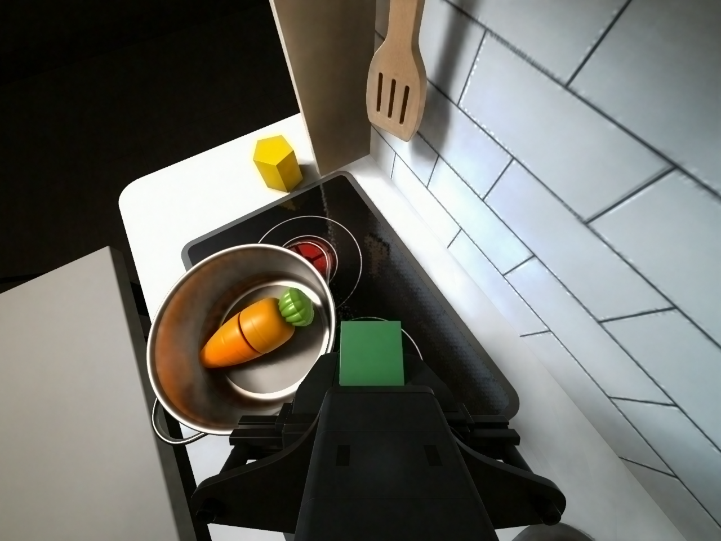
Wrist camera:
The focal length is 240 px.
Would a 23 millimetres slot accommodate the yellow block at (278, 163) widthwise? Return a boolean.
false

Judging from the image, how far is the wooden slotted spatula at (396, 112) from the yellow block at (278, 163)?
The distance is about 124 millimetres.

